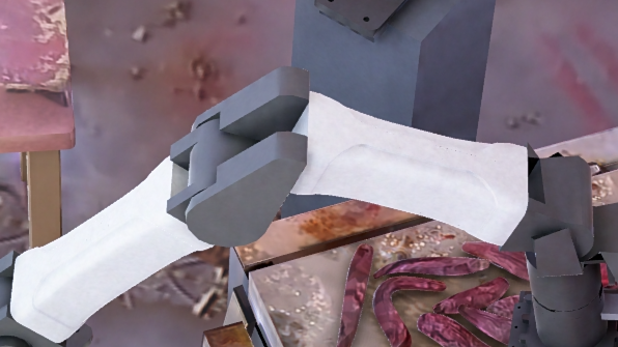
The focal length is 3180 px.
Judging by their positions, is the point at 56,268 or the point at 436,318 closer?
the point at 56,268

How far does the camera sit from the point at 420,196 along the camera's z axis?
241.0 cm

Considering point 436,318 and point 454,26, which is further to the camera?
point 454,26

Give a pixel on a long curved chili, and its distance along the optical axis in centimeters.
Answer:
(401, 333), 272.5 centimeters

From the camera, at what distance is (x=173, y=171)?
244.8 cm

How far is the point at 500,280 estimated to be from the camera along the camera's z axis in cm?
277.1

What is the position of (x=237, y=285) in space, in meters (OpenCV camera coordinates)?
(-0.063, 0.100, 2.833)

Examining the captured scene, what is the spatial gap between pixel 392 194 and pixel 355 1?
0.577 meters

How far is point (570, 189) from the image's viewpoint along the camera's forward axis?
243.6 centimetres

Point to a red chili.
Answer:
(356, 272)

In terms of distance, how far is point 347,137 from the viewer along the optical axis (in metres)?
2.382

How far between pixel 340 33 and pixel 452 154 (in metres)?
0.625

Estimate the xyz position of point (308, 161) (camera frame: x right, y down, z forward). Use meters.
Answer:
(0.000, -0.009, 2.365)

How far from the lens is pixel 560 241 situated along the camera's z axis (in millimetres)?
2428

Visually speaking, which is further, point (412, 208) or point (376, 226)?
point (376, 226)

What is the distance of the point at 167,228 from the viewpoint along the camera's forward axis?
2437 mm

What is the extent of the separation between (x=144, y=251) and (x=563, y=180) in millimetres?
329

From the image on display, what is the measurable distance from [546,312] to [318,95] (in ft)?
0.910

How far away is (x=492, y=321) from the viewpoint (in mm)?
2730
